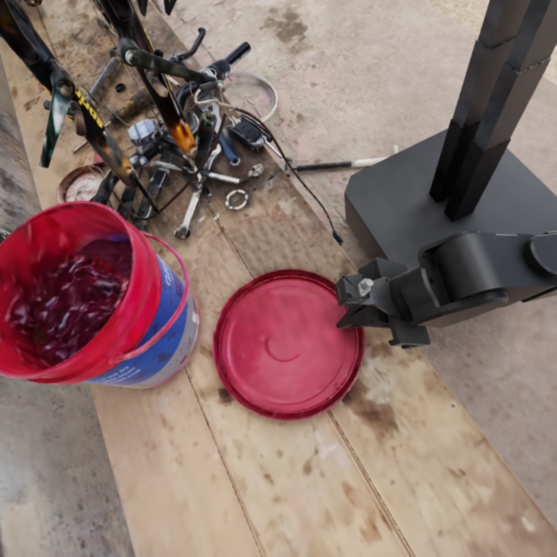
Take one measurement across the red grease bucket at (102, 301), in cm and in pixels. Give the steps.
True size ≈ 20.6 cm
Opposite edges: (100, 203), (100, 384)
Size in pixels = 384 − 203 = 181 px
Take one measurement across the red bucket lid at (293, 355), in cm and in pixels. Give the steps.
True size ≈ 21.5 cm
Opposite edges: (245, 283), (328, 408)
Size in pixels = √((328 − 245)² + (408 − 283)²) = 150 px
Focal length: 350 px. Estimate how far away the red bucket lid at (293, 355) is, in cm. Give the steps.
Depth = focal length × true size / size in pixels = 350 × 21.5 / 150 = 50.2 cm
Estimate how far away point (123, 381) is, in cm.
43.6
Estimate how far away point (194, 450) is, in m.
0.463
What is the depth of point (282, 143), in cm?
188.8
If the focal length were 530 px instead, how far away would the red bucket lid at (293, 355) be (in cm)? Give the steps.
Depth = focal length × true size / size in pixels = 530 × 21.5 / 150 = 76.0 cm
